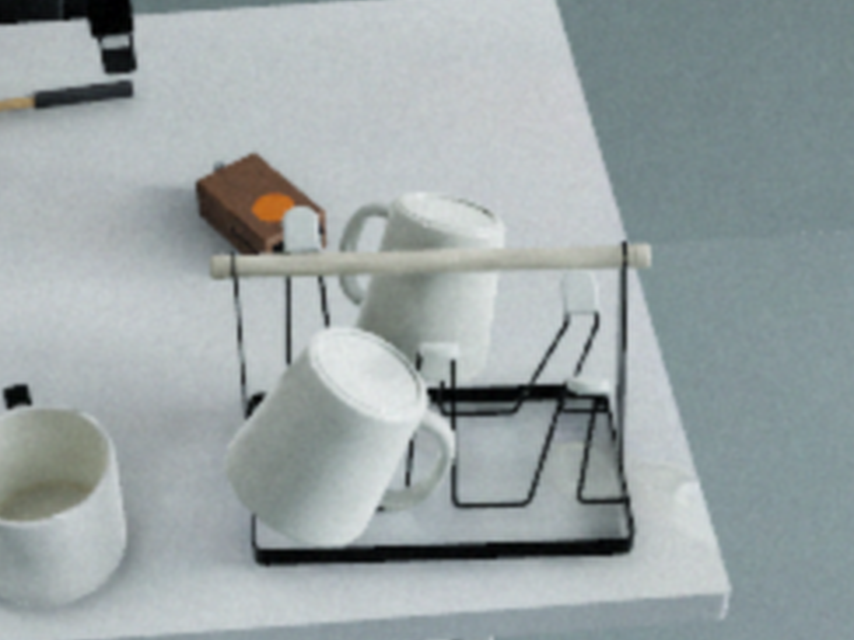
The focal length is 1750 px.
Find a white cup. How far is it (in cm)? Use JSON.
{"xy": [68, 487], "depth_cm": 102.3}
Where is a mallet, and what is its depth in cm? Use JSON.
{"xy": [75, 96], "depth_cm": 130.9}
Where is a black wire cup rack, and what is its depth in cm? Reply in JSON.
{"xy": [299, 239], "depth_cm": 96.7}
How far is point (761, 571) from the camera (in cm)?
188.4
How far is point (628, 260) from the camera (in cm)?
91.5
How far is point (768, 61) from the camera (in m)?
2.579
